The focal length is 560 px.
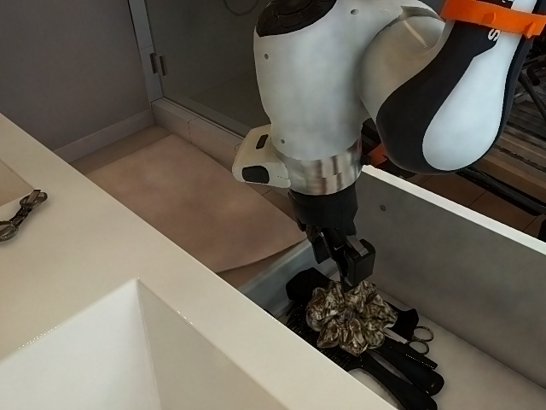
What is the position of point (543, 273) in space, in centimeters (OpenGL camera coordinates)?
(28.5, -7.2, -58.5)

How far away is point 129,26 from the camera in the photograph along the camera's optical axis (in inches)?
90.21

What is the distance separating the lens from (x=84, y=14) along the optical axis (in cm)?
214.0

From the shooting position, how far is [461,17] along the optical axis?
36.9cm

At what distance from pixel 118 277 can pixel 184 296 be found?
0.066 meters

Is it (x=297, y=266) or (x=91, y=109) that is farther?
(x=91, y=109)

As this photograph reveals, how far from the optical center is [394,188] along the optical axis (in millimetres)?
685

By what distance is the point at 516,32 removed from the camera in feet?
1.230

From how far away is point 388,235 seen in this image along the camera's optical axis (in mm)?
733

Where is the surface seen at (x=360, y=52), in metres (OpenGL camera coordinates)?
(0.074, 0.130, -0.474)

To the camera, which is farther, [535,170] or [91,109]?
[91,109]

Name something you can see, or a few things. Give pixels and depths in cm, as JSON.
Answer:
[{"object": "folding scissors", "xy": [12, 222], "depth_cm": 53.4}, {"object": "patterned scrunchie", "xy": [333, 302], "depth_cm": 69.9}]

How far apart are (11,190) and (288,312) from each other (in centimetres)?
38.1

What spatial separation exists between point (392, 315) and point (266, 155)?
0.294m

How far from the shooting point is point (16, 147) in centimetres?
66.2

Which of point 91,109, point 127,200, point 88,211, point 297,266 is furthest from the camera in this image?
point 91,109

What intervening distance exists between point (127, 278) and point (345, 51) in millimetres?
263

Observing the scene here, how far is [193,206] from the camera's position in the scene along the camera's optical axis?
2032mm
